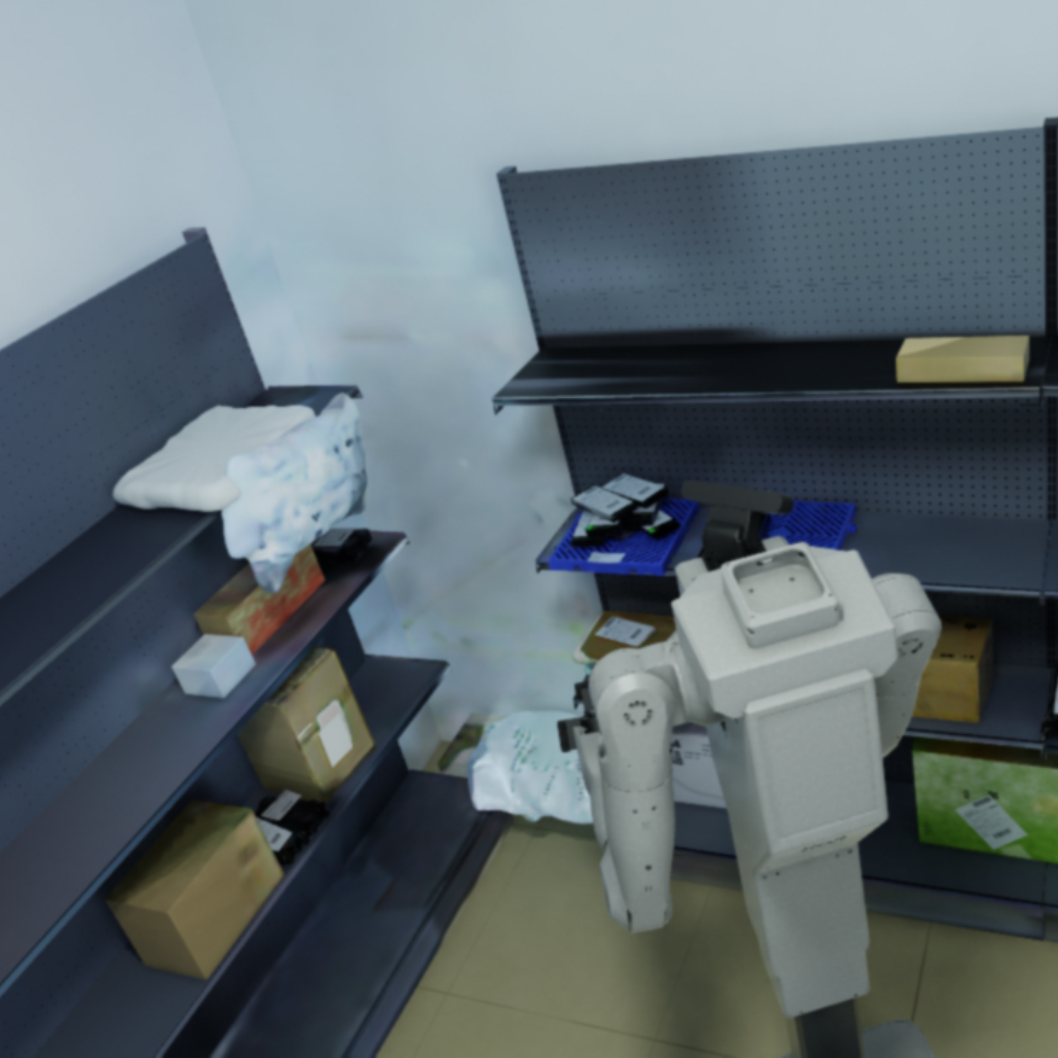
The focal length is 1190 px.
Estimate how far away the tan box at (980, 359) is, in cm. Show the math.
Actual size ≈ 25.2 cm
Opposite edges: (895, 359), (1029, 359)
Apparent size = 1029 − 895 = 134 px
Depth = focal length × actual size ÷ apparent size = 1190 × 25.2 ÷ 134 = 223.8 cm
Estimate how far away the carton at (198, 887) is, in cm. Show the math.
Actual size ≈ 27.9 cm
Opposite edges: (151, 846), (244, 927)
Apparent size = √((244 − 151)² + (927 − 846)²) = 123 px
Depth = focal length × actual size ÷ apparent size = 1190 × 27.9 ÷ 123 = 269.9 cm
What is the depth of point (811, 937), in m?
2.077
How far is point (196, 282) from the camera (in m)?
2.858
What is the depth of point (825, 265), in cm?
260.1
